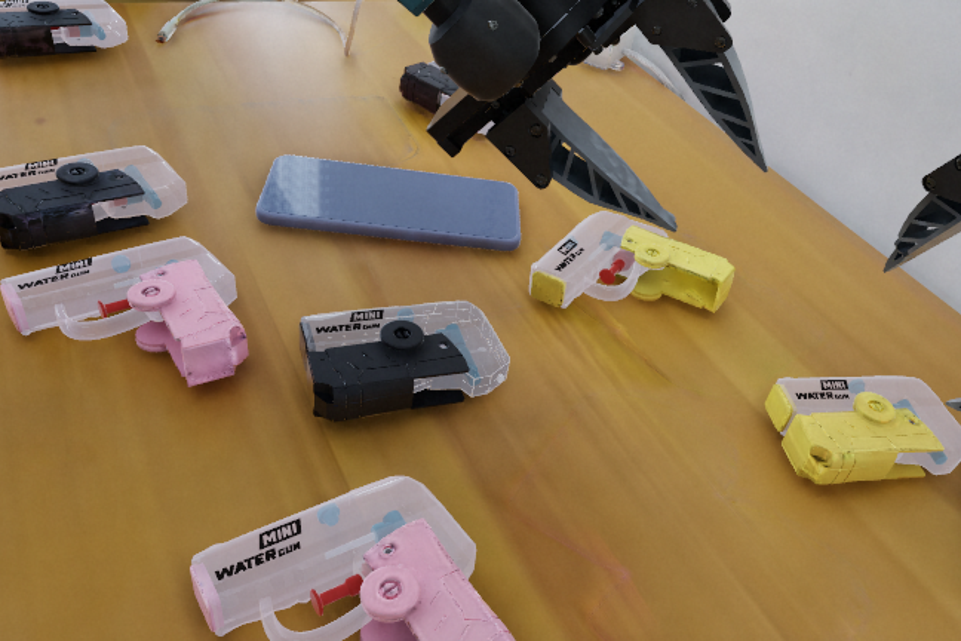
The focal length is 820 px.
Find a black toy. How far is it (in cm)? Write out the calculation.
Location: (359, 377)
Edges: (307, 388), (467, 364)
Span in pixels = sqrt((467 - 307)^2 + (388 - 364)^2) = 162 px
True span ≈ 7.3 cm
Distance = focal length * true span / span in pixels = 820 * 7.3 / 162 = 37.0 cm
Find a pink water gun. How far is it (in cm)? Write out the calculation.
Location: (387, 531)
Edges: (193, 558), (476, 558)
Span in pixels = 476 - 193 = 283 px
True span ≈ 10.1 cm
Distance = focal length * true span / span in pixels = 820 * 10.1 / 283 = 29.3 cm
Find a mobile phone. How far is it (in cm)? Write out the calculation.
Location: (378, 212)
Edges: (264, 188), (518, 217)
Span in pixels = sqrt((518 - 264)^2 + (217 - 188)^2) = 256 px
True span ≈ 15.8 cm
Distance = focal length * true span / span in pixels = 820 * 15.8 / 256 = 50.6 cm
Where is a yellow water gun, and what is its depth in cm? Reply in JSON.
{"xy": [883, 439], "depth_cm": 40.1}
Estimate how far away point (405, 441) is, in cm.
38.1
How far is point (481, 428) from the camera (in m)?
0.396
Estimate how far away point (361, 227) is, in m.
0.493
